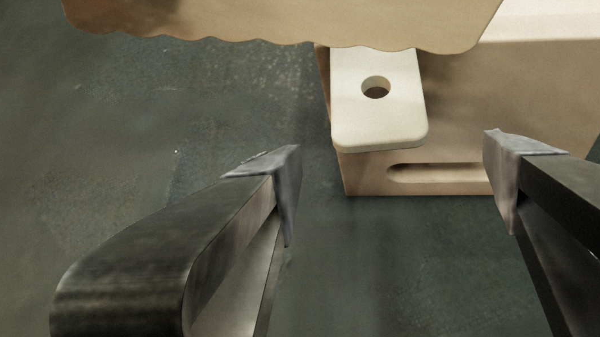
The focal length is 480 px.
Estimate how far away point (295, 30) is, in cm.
14.4
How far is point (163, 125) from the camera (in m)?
0.327
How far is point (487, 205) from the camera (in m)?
0.275
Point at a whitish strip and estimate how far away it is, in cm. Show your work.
Pixel: (390, 71)
Edges: (330, 101), (423, 94)
Span in pixels = sqrt((423 - 330)^2 + (101 - 94)^2) = 93 px
Real span: about 3.0 cm
Distance from the camera = focal length * real span / span in pixels = 480 * 3.0 / 93 = 15.5 cm
